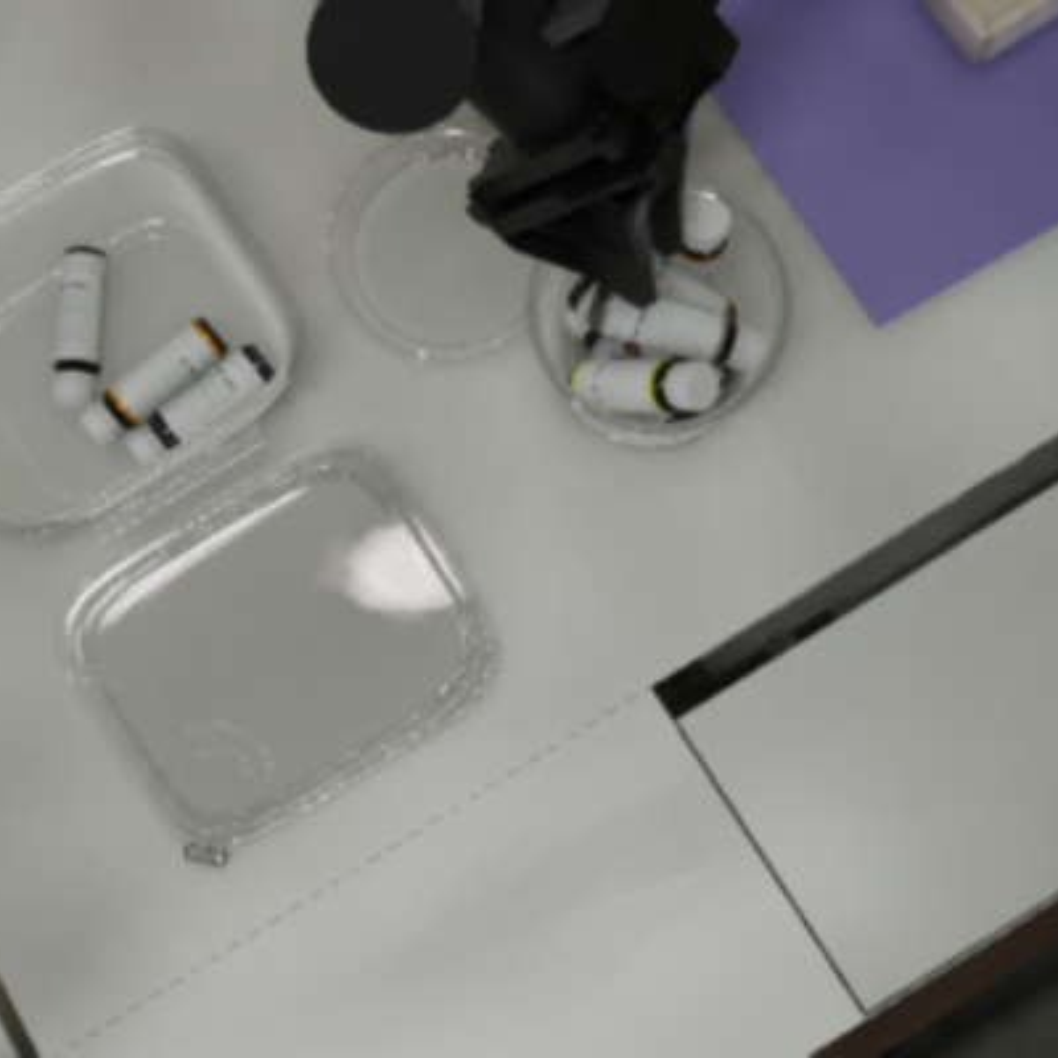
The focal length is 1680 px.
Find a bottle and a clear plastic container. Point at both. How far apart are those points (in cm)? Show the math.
Bottle: pixel (183, 368), depth ≈ 81.6 cm
Clear plastic container: pixel (300, 559), depth ≈ 78.2 cm
Gap in the image plane ≈ 10.9 cm
Depth gap = 81.6 − 78.2 = 3.4 cm
Total distance = √(gap in the image plane² + depth gap²) = √(10.9² + 3.4²) = 11.4 cm
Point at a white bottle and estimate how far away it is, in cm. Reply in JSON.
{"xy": [607, 382], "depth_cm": 76.9}
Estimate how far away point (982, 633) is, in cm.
77.1
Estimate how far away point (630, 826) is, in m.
0.77
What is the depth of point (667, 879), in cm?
76.5
